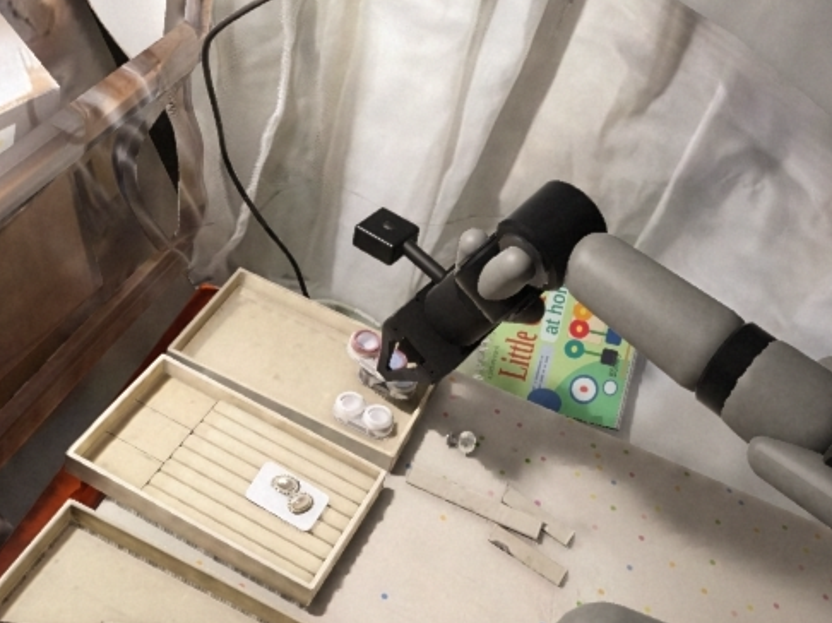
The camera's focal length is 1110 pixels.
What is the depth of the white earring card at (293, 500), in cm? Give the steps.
Real span ≈ 6.0 cm
Opposite edges: (255, 477), (318, 515)
Apparent span = √((318 - 255)² + (515 - 477)²) = 74 px
Depth = focal length × real span / apparent span = 1110 × 6.0 / 74 = 90.0 cm
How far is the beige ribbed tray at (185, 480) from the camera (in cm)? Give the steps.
Real span ≈ 23.0 cm
Opposite edges: (110, 407), (349, 540)
Apparent span = √((349 - 110)² + (540 - 407)²) = 274 px
Depth = focal length × real span / apparent span = 1110 × 23.0 / 274 = 93.2 cm
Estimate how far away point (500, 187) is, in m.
1.191
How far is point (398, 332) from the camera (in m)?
0.901
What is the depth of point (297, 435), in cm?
95.1
